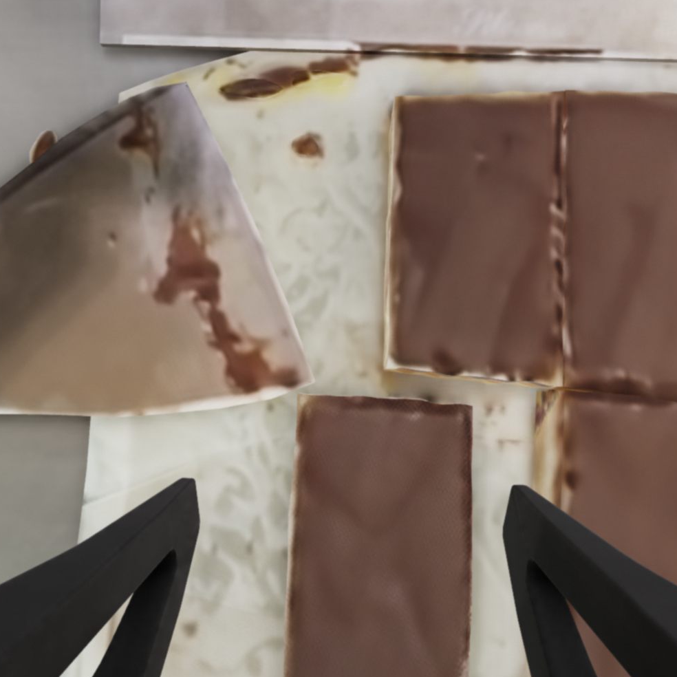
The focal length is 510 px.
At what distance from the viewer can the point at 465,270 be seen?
0.161m

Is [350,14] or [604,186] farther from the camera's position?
[350,14]

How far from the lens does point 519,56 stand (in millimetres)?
193

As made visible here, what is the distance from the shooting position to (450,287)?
0.526 feet

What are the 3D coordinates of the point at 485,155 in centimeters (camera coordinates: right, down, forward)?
(4.8, -6.0, 16.5)

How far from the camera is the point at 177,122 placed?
192 mm

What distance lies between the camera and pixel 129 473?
17.9cm

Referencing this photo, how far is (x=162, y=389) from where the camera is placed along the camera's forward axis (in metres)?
0.178

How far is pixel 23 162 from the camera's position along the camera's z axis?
0.641 feet

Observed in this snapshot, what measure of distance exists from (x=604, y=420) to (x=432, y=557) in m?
0.067

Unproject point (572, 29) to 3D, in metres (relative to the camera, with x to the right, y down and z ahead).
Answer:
(0.090, -0.118, 0.193)

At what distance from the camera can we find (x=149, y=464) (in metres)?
0.179

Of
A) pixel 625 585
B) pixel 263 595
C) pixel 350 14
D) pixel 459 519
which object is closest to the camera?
pixel 625 585

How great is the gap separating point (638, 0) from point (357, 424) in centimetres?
19.6

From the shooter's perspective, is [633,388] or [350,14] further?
[350,14]

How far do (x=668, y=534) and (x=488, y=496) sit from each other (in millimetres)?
53

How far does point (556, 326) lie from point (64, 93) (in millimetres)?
202
